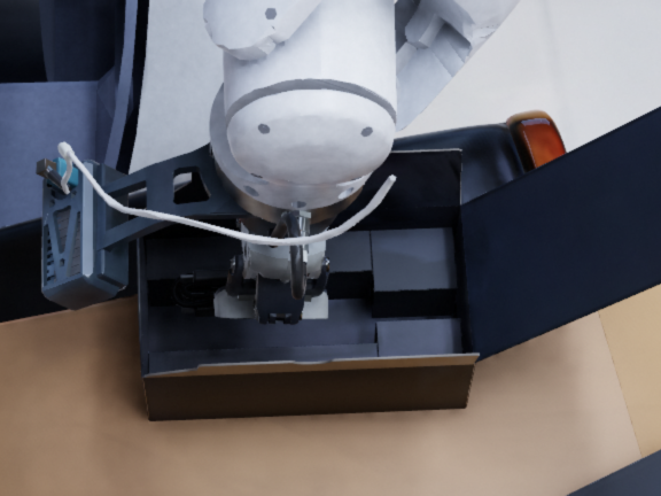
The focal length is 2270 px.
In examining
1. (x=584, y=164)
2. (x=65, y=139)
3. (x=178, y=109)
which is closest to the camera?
(x=584, y=164)

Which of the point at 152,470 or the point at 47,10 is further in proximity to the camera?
the point at 47,10

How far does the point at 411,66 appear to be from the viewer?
103.1cm

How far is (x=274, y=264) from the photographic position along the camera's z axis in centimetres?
110.7

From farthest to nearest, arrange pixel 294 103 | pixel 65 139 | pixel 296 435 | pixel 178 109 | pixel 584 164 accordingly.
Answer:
pixel 65 139
pixel 178 109
pixel 296 435
pixel 584 164
pixel 294 103

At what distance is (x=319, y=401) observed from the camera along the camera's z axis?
125.8 centimetres

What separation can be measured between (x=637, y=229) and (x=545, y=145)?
32.1 cm

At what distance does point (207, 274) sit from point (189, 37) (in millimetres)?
420

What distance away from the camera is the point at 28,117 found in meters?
1.71

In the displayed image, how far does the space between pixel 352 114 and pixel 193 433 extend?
1.196ft

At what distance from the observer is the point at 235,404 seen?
125.6 centimetres

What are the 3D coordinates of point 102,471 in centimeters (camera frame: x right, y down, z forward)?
(-12.7, 12.4, 126.1)

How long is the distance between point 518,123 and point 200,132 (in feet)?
0.79

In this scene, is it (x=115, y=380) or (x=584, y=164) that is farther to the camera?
(x=115, y=380)

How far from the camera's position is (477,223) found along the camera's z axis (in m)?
1.24

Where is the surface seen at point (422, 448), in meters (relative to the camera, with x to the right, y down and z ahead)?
(0.052, 0.112, 1.271)

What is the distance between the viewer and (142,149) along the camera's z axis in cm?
159.0

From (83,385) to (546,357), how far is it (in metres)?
0.26

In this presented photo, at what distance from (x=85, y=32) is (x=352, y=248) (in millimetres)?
648

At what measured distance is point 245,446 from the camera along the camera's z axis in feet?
4.16

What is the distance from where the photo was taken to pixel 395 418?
4.194 feet

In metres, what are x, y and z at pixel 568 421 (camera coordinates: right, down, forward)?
(0.134, 0.098, 1.280)

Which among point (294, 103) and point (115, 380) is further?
point (115, 380)
